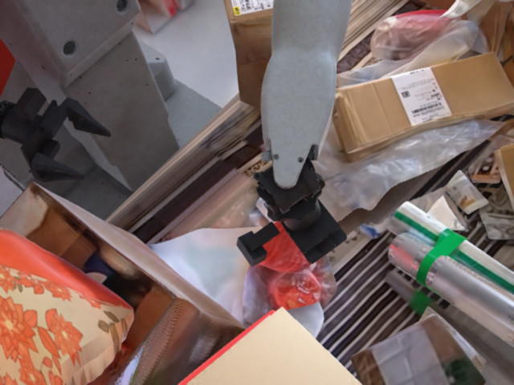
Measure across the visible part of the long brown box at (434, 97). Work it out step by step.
Real span ≈ 31.5 cm
Endpoints: (339, 121), (509, 79)
Span in pixels = √((509 − 339)² + (121 − 79)²) = 175 px
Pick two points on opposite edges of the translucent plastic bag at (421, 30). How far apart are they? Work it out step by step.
Real span ≈ 18.5 cm
Endpoints: (370, 45), (460, 20)
Span in pixels = √((460 − 370)² + (45 − 20)²) = 93 px
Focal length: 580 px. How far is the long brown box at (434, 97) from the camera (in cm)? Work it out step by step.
Distance = focal length × real span ÷ span in pixels = 580 × 31.5 ÷ 175 = 104.4 cm
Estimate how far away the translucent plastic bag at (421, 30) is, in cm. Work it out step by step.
Distance = focal length × real span ÷ span in pixels = 580 × 18.5 ÷ 93 = 115.4 cm
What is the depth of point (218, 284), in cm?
103.9
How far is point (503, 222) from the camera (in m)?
1.038
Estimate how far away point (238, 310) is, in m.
1.018
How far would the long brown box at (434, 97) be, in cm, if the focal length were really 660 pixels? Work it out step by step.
Distance = focal length × real span ÷ span in pixels = 660 × 31.5 ÷ 175 = 118.8 cm
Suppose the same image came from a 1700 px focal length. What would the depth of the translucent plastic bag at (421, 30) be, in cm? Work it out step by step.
Distance = focal length × real span ÷ span in pixels = 1700 × 18.5 ÷ 93 = 338.2 cm
